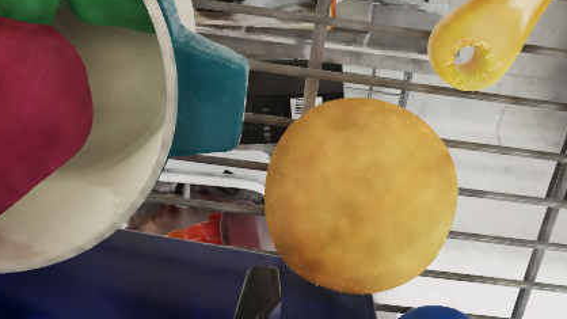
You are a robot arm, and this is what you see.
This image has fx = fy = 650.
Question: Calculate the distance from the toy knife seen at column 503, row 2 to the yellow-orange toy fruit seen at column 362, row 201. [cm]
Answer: ~8.1 cm

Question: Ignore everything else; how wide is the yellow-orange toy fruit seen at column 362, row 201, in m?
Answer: ~0.060 m

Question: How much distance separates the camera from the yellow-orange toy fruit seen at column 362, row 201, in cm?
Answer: ~18.7 cm

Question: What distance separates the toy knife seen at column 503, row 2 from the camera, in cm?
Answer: ~20.9 cm

